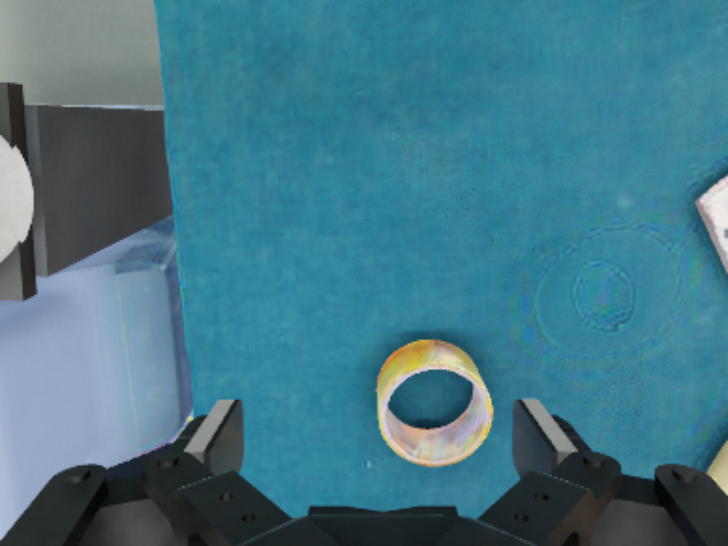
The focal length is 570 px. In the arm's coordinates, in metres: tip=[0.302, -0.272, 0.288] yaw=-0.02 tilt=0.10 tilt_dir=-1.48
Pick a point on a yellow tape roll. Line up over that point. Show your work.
Yellow tape roll: at (424, 355)
Going straight down, the gripper lands at: (367, 239)
Offset right in the image ≈ 0.046 m
Offset up in the image ≈ -0.088 m
Image right, in the arm's axes = (cos(yaw), sin(yaw)) = (cos(-0.02), sin(-0.02)) = (1.000, -0.020)
Image up, in the arm's axes = (-sin(yaw), cos(yaw)) = (0.020, 1.000)
Move = offset right × image right + offset up × image up = 0.046 × (1.000, -0.020) + (-0.088) × (0.020, 1.000) = (0.044, -0.089) m
New position = tip + move = (0.302, -0.272) + (0.044, -0.089) = (0.346, -0.361) m
Distance to move = √(0.044² + (-0.089)²) = 0.099 m
Lined up before moving (within 0.02 m)? 0.099 ≥ 0.02, so no
